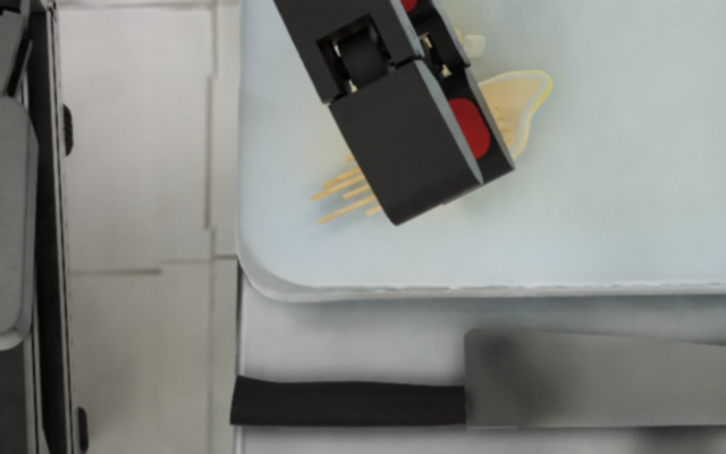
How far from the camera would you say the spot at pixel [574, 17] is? About 75.4 centimetres.
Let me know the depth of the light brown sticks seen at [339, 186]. About 72.8 centimetres.
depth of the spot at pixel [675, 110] About 74.0 centimetres.
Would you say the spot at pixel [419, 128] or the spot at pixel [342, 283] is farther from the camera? The spot at pixel [342, 283].
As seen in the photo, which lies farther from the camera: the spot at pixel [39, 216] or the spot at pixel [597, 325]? The spot at pixel [39, 216].
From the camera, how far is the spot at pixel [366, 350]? About 75.4 centimetres.
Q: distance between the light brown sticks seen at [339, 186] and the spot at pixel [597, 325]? About 14.8 centimetres.
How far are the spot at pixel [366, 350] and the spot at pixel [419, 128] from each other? About 21.0 centimetres.
